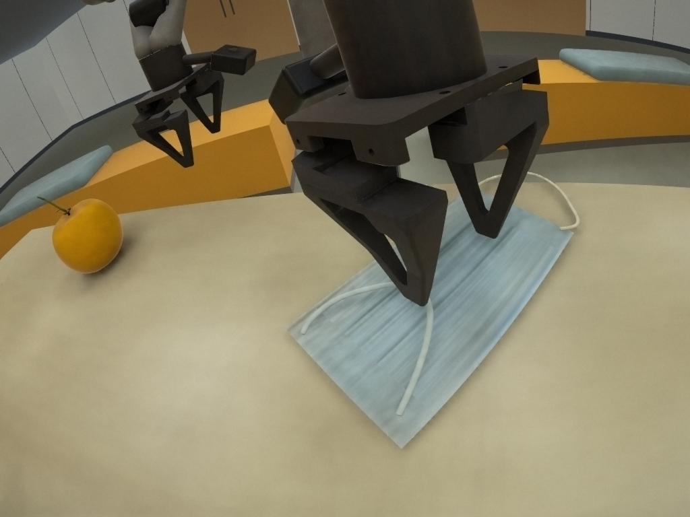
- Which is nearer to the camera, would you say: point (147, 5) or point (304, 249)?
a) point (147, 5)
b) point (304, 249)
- b
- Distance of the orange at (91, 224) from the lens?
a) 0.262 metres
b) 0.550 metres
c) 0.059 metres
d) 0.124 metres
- a
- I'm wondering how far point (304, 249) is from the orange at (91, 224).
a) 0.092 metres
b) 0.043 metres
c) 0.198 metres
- c
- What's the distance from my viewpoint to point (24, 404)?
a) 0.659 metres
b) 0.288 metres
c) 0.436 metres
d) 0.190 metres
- d
